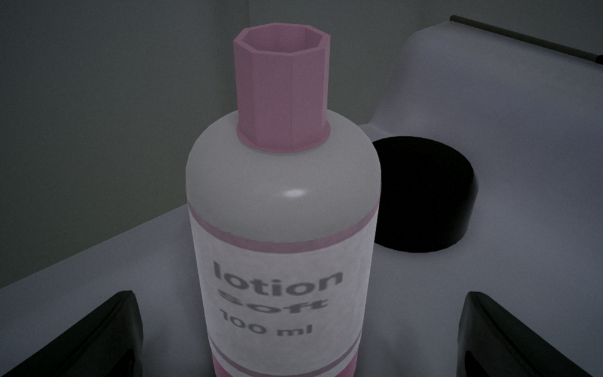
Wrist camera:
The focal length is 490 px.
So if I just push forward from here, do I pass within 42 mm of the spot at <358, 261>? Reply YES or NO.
YES.
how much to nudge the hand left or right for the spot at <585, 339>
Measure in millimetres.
I'd say 92 mm right.
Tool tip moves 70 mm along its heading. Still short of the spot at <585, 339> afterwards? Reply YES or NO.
NO.
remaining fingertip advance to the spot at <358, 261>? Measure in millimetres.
Close to 6 mm.
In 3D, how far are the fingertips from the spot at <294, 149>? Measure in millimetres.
About 37 mm straight-line.
